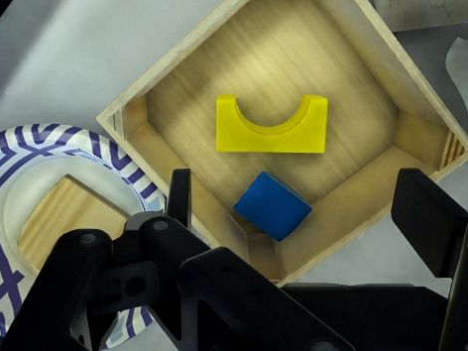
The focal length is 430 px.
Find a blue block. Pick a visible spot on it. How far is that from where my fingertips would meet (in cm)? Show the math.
Where the fingertips would meet: pixel (287, 179), depth ≈ 17.0 cm
Blue block: pixel (262, 202), depth ≈ 26.1 cm
Ahead = object depth − fingertip depth = 26.1 − 17.0 = 9.1 cm
Right of the fingertips ≈ 0.3 cm
Down from the fingertips ≈ 1.9 cm
Total distance = √(ahead² + right² + down²) = √(9.1² + 0.3² + 1.9²) = 9.3 cm
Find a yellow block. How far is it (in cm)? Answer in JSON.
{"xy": [229, 118], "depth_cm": 23.6}
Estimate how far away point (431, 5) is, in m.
0.183
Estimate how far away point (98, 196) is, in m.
0.281
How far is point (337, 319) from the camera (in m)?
0.086
